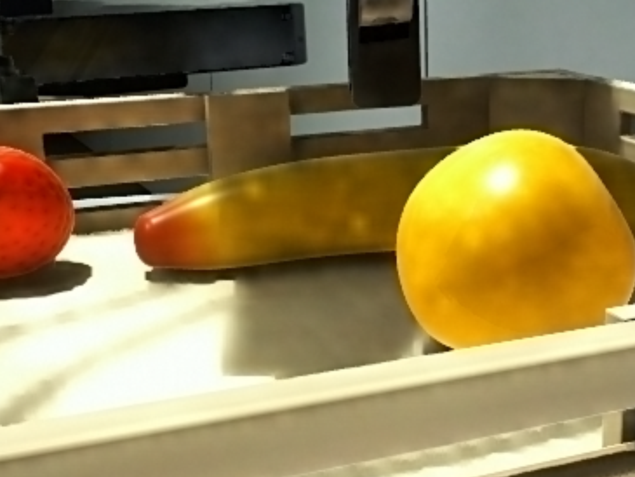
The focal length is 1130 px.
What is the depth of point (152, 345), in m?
0.294
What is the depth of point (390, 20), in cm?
34.1
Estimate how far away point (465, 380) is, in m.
0.145
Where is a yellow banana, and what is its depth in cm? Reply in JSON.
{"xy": [242, 227], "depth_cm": 35.0}
